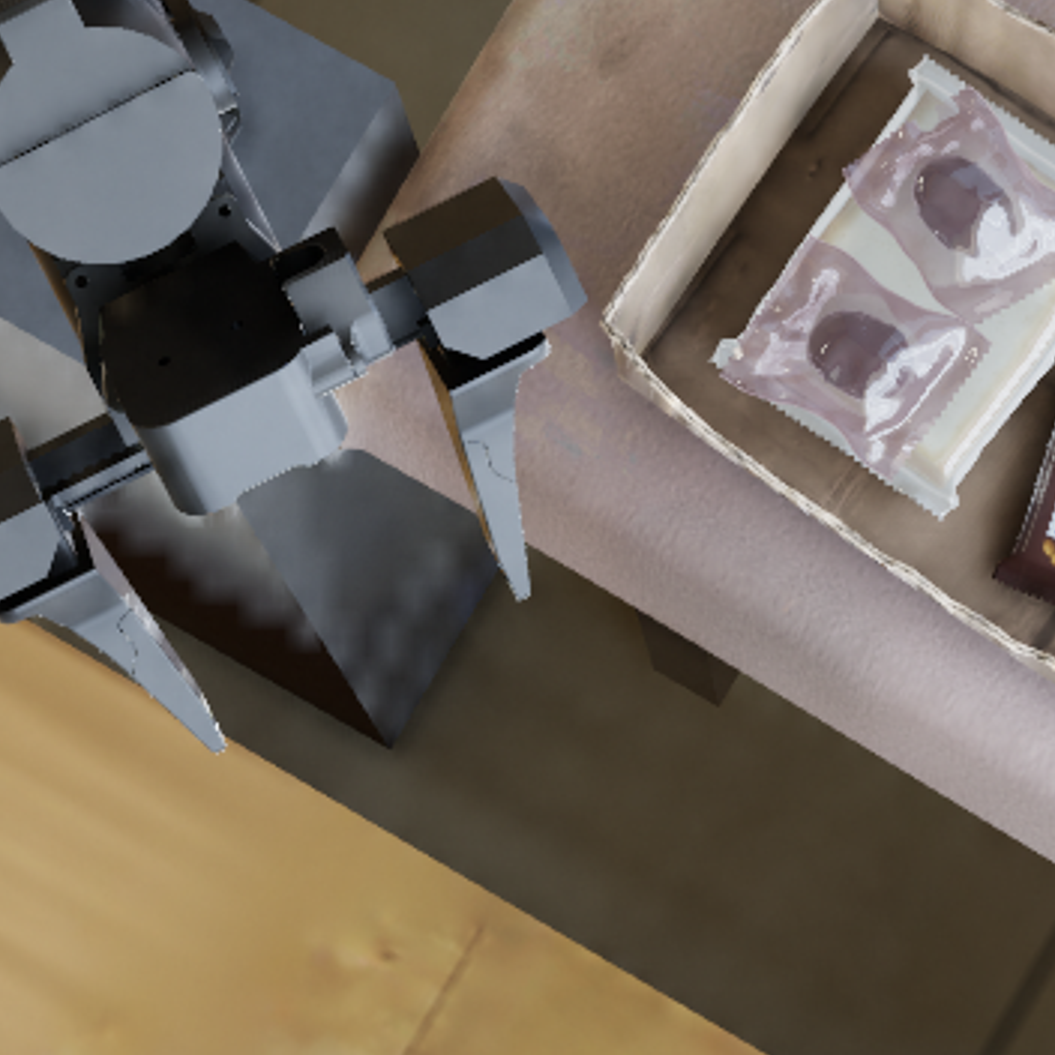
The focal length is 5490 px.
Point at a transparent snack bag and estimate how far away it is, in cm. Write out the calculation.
Location: (939, 184)
Opposite edges: (905, 124), (1041, 290)
Apparent size = √((1041 − 905)² + (290 − 124)²) = 215 px
Real size ≈ 7.4 cm
Depth = focal length × real size ÷ apparent size = 5490 × 7.4 ÷ 215 = 189.0 cm
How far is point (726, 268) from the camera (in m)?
1.878
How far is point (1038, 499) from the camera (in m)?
1.844
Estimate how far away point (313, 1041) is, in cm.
210.1
